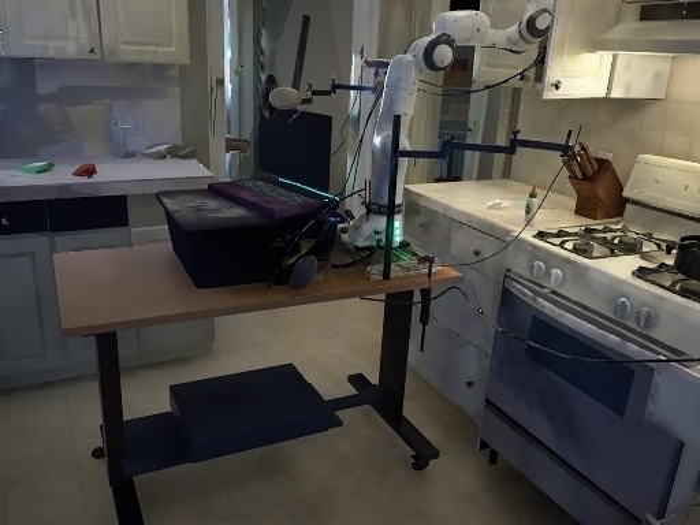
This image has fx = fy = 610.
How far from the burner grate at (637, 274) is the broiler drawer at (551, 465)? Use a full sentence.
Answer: The distance of the broiler drawer at (551, 465) from the burner grate at (637, 274) is about 0.70 m.
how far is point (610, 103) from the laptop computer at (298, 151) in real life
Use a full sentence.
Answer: Point (610, 103) lies at a distance from the laptop computer at (298, 151) of about 1.33 m.
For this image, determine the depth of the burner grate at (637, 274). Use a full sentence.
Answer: The z-distance from the camera to the burner grate at (637, 274) is 1.73 m.
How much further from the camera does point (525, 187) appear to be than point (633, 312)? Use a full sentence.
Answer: The additional distance from the camera to point (525, 187), beyond point (633, 312), is 1.19 m.
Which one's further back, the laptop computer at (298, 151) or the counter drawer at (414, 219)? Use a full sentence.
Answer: Of the laptop computer at (298, 151) and the counter drawer at (414, 219), the camera is farther from the counter drawer.
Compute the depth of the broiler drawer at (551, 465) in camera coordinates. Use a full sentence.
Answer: The distance between the lens and the broiler drawer at (551, 465) is 2.00 m.
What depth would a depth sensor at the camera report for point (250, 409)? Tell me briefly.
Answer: The depth of point (250, 409) is 2.11 m.
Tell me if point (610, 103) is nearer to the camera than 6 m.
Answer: Yep.
